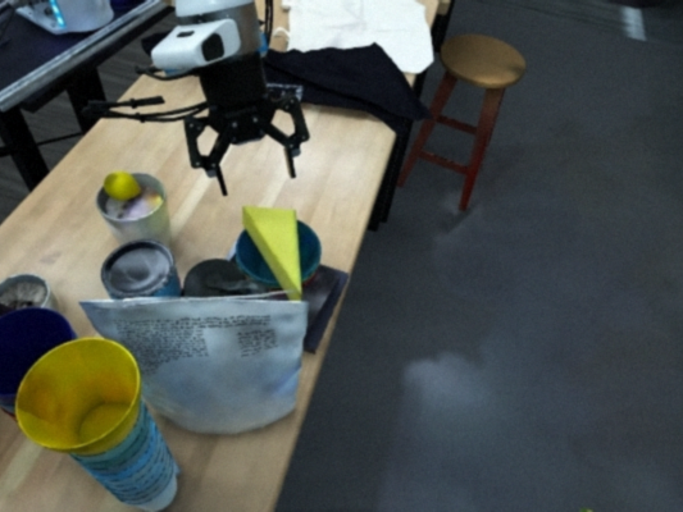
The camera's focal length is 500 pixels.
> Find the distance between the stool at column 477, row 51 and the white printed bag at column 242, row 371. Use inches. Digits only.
72.9
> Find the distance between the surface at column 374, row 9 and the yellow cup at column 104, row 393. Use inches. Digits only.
51.0
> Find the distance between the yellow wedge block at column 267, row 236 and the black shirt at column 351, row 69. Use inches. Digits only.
26.2
